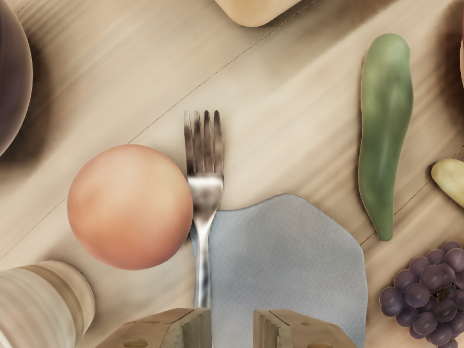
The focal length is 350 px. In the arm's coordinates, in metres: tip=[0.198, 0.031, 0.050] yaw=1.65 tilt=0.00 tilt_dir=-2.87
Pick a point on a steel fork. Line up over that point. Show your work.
Steel fork: pixel (205, 204)
Where the gripper would land: (236, 274)
Gap right in the picture ≈ -0.019 m
Gap up in the picture ≈ 0.046 m
Picture right, in the arm's axes = (cos(yaw), sin(yaw)) = (cos(1.65), sin(1.65)) = (-0.079, 0.997)
Picture up, in the arm's axes = (-sin(yaw), cos(yaw)) = (-0.997, -0.079)
Move = gap right × picture right + gap up × picture up = -0.019 × (-0.079, 0.997) + 0.046 × (-0.997, -0.079) = (-0.044, -0.023) m
New position = tip + move = (0.198, 0.031) + (-0.044, -0.023) = (0.154, 0.008) m
Length of the move = √((-0.044)² + (-0.023)²) = 0.050 m
Lined up already (within 0.02 m)? 0.050 ≥ 0.02, so no
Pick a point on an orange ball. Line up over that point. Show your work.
Orange ball: pixel (116, 207)
Where the gripper would land: (236, 274)
Gap right in the picture ≈ -0.054 m
Gap up in the picture ≈ 0.049 m
Picture right, in the arm's axes = (cos(yaw), sin(yaw)) = (cos(1.65), sin(1.65)) = (-0.079, 0.997)
Picture up, in the arm's axes = (-sin(yaw), cos(yaw)) = (-0.997, -0.079)
Move = gap right × picture right + gap up × picture up = -0.054 × (-0.079, 0.997) + 0.049 × (-0.997, -0.079) = (-0.045, -0.058) m
New position = tip + move = (0.198, 0.031) + (-0.045, -0.058) = (0.153, -0.027) m
Length of the move = √((-0.045)² + (-0.058)²) = 0.073 m
Lined up already (within 0.02 m)? 0.073 ≥ 0.02, so no
